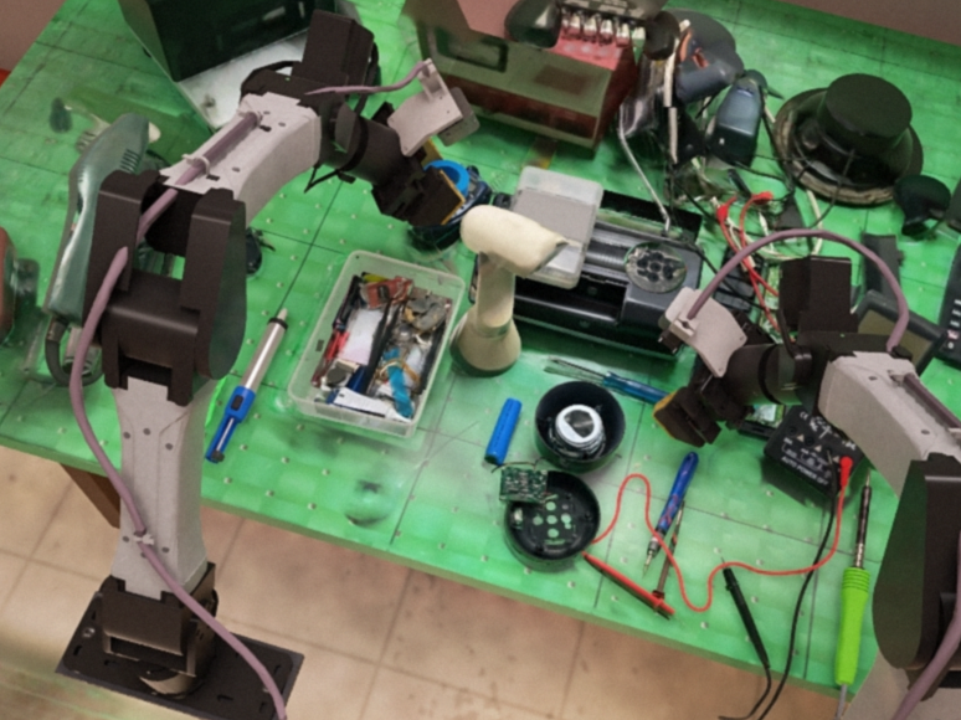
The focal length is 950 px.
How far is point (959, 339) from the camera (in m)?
1.116
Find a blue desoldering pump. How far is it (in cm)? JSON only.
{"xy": [258, 359], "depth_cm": 102.8}
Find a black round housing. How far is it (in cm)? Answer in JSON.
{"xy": [522, 540], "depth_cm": 97.4}
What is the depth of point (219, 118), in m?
1.154
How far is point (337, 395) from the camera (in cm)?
99.7
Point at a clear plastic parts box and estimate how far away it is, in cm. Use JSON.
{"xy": [355, 260], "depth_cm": 108.0}
